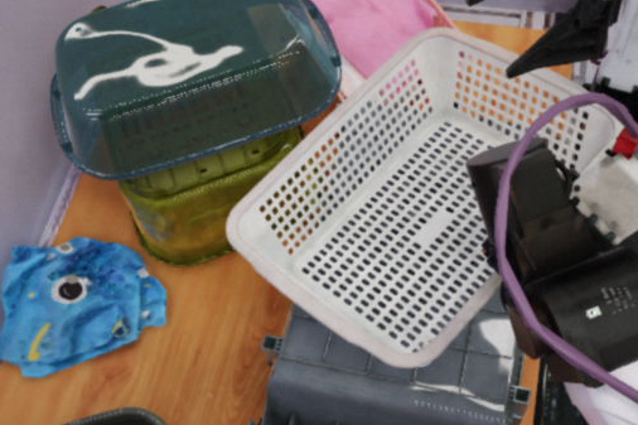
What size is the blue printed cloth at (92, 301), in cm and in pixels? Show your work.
True size ≈ 21.7 cm
Edge pixels: (5, 315), (166, 291)
Size in pixels = √((166 - 5)² + (315 - 291)²) = 163 px
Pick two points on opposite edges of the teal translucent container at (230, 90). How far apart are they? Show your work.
True size ≈ 38.6 cm
Edge pixels: (52, 117), (327, 25)
Size in pixels = √((327 - 52)² + (117 - 25)²) = 290 px
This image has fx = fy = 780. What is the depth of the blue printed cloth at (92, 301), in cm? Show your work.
Distance = focal length · true size / size in pixels = 780 · 21.7 / 163 = 103.8 cm
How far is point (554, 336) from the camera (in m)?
0.428
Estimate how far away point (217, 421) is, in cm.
99.1
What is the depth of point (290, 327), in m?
0.867
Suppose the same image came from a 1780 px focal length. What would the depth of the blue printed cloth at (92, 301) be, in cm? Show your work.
Distance = focal length · true size / size in pixels = 1780 · 21.7 / 163 = 237.0 cm
